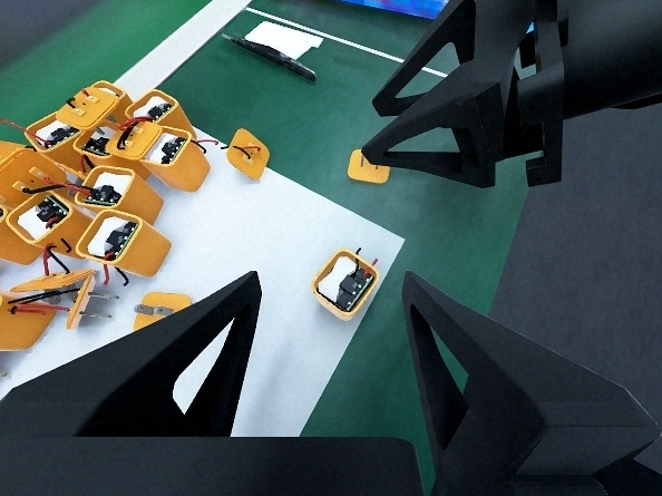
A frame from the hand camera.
The estimated depth of the point at (19, 261) from the camera is 0.19 m.
Of the point at (206, 396) and the orange plug adapter at (341, 289), the shallower in depth is the point at (206, 396).
In camera coordinates, the point at (358, 167) has a depth of 0.22 m.
The point at (605, 26) lies at roughly 0.10 m from the camera.
Of the point at (247, 292) and the point at (162, 154), the one in front from the camera's view is the point at (247, 292).
A straight line from the orange plug adapter at (341, 289) to the point at (247, 292) would be 0.06 m long.
The point at (542, 62) appears at a camera distance of 0.09 m.
The Euclidean distance from the point at (162, 154) to the point at (206, 396) measures 0.18 m.
